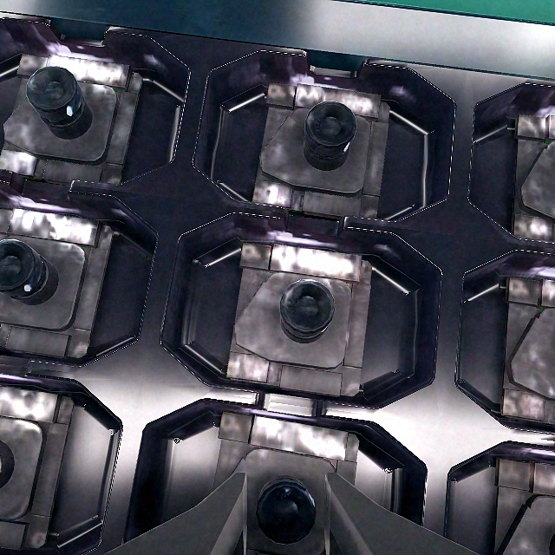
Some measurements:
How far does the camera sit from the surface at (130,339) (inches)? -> 7.3 in
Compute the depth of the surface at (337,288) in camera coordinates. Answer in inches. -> 7.1 in
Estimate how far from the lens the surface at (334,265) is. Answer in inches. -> 7.1 in
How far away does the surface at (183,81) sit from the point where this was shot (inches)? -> 7.7 in
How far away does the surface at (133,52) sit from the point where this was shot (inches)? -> 7.7 in
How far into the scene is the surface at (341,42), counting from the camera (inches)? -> 7.4 in
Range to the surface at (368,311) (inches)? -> 7.3 in
